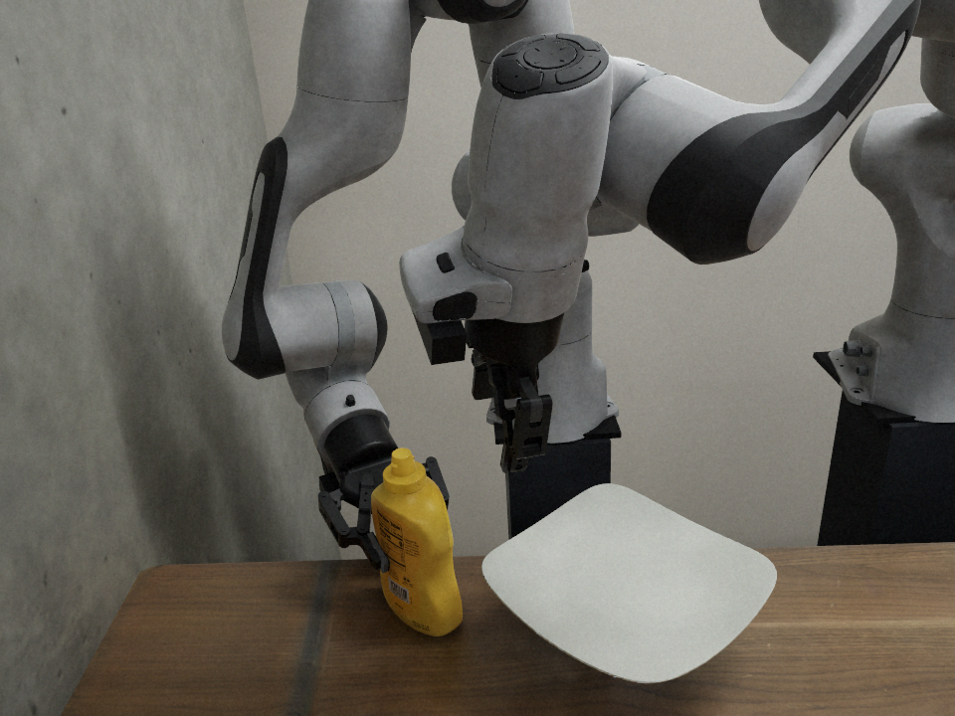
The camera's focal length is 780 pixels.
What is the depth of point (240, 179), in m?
1.375
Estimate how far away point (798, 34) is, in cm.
58.3
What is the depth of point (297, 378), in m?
0.915
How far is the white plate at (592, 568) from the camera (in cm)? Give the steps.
Real size ≈ 21.2 cm
Edge pixels: (519, 533), (735, 639)
Apparent size = √((735 - 519)² + (639 - 533)²) = 241 px
Depth = focal length × real size / apparent size = 780 × 21.2 / 241 = 68.6 cm
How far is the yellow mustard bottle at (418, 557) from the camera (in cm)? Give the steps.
Real size ≈ 6.2 cm
Edge pixels: (390, 561), (452, 553)
Apparent size = √((452 - 390)² + (561 - 553)²) = 63 px
Depth = focal length × real size / apparent size = 780 × 6.2 / 63 = 76.8 cm
